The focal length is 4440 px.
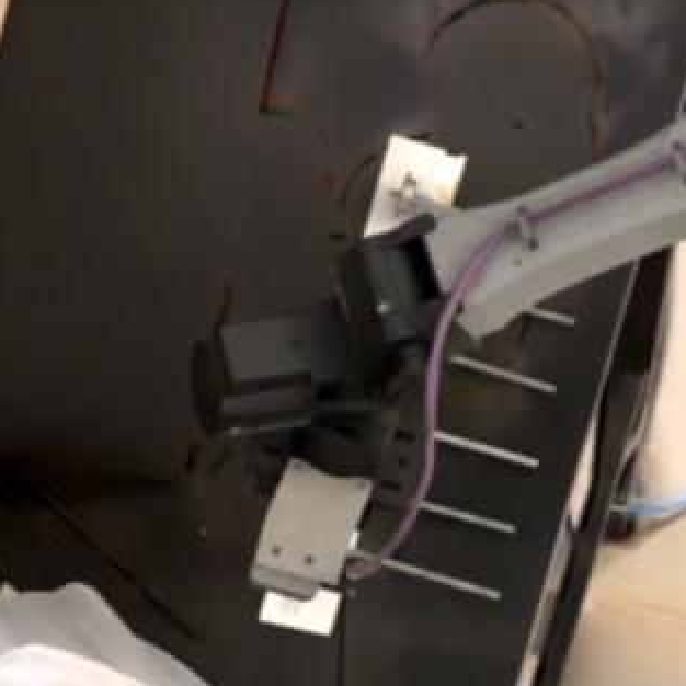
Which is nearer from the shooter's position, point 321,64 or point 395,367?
point 395,367

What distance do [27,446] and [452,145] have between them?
13.77 inches

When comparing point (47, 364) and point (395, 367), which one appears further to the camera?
point (47, 364)

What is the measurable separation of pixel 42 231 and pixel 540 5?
370mm

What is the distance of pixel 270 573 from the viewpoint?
8.622 ft

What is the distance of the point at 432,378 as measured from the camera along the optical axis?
2.476 metres

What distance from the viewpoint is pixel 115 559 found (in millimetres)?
2805

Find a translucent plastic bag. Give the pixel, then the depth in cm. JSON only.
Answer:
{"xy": [14, 647], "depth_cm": 242.4}

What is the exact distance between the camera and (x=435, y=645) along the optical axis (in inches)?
109.55

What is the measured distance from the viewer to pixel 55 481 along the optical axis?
9.278ft

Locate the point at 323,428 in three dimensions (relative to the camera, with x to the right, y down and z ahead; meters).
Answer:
(-0.012, 0.050, 2.605)

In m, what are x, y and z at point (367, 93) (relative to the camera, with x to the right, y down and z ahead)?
(0.016, -0.166, 2.949)

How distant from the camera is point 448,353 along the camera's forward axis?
2538 millimetres

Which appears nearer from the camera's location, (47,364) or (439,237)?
(439,237)

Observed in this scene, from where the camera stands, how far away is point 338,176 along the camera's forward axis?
2.922 metres

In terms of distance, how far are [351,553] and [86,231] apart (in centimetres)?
30.6

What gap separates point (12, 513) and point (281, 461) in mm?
242

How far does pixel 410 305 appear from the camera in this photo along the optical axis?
251.0 centimetres
